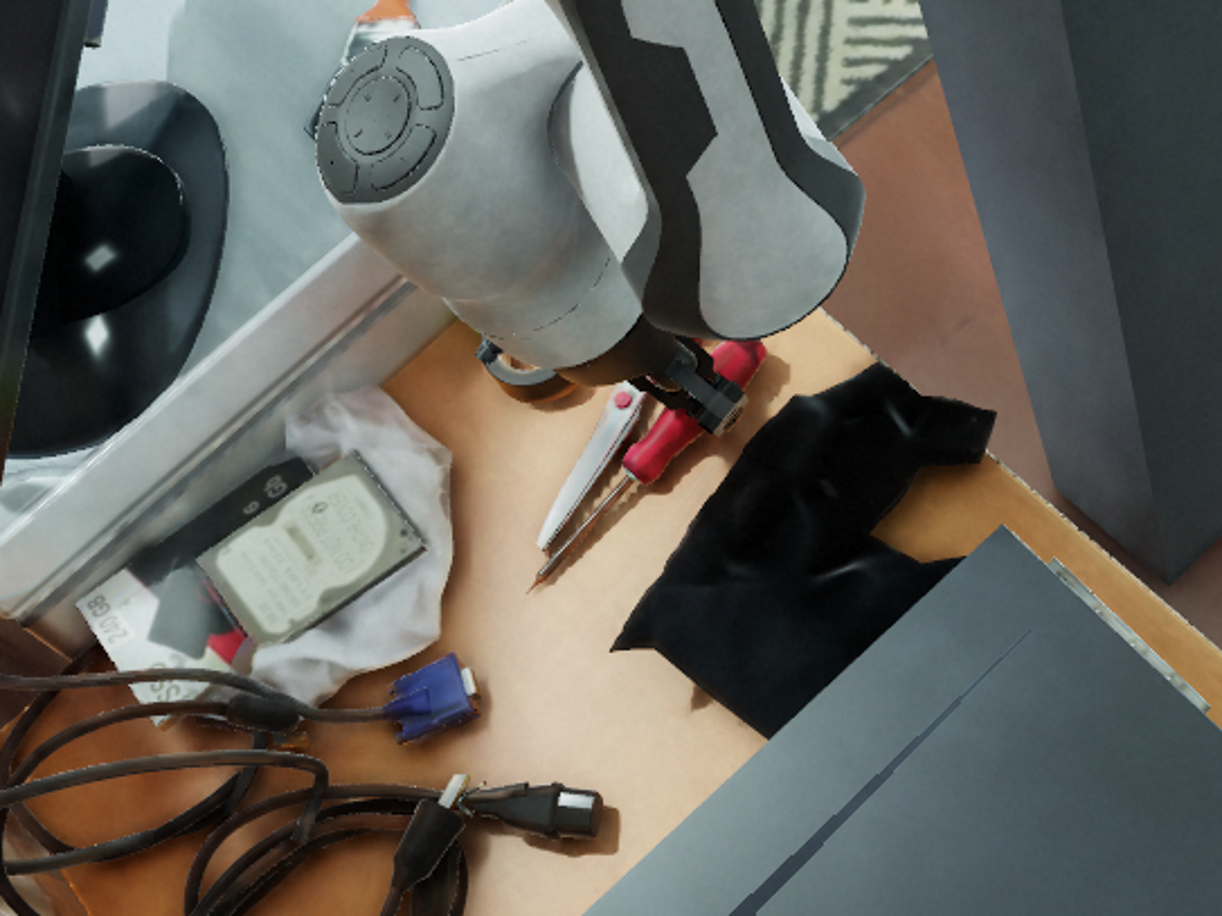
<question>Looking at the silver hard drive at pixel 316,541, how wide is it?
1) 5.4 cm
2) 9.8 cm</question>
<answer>2)</answer>
